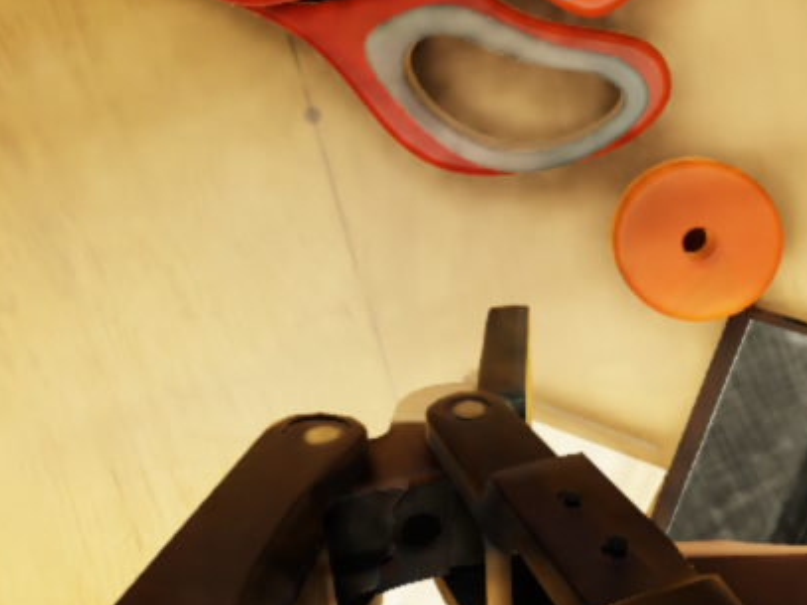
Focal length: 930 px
What's the spatial distance between the orange disc @ column 643, row 250 and the orange handled scissors @ column 369, row 46?
Answer: 0.08 meters.
Ignore everything else; how wide is the orange disc @ column 643, row 250?
Answer: 0.04 meters.
Report the depth value at the orange disc @ column 643, row 250.
Answer: 0.21 meters.
